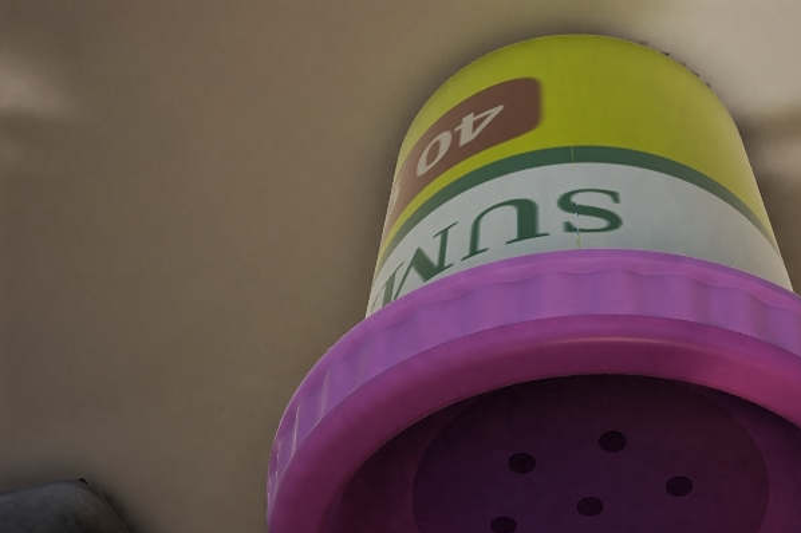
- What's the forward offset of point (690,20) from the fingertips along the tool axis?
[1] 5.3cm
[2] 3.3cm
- [1]
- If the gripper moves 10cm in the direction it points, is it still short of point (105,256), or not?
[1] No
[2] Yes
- [1]
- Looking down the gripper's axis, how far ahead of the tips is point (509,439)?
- 0.5cm
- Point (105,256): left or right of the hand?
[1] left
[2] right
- [1]
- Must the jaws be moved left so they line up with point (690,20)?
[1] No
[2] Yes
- [1]
